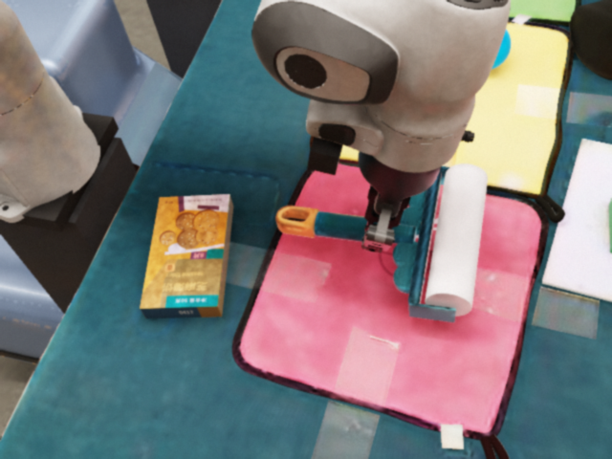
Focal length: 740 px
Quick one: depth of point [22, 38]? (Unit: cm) Depth: 78.0 centimeters.
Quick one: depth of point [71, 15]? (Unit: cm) Depth: 108.5 centimeters.
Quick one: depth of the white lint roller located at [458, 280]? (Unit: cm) Depth: 70.0 centimeters.
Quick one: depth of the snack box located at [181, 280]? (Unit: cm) Depth: 80.5 centimeters.
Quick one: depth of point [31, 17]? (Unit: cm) Depth: 109.3 centimeters.
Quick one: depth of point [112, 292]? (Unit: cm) Depth: 83.6 centimeters.
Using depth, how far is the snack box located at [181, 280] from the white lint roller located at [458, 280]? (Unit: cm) 29.9 centimeters or so.
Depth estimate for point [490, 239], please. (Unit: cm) 81.6 centimeters, roughly.
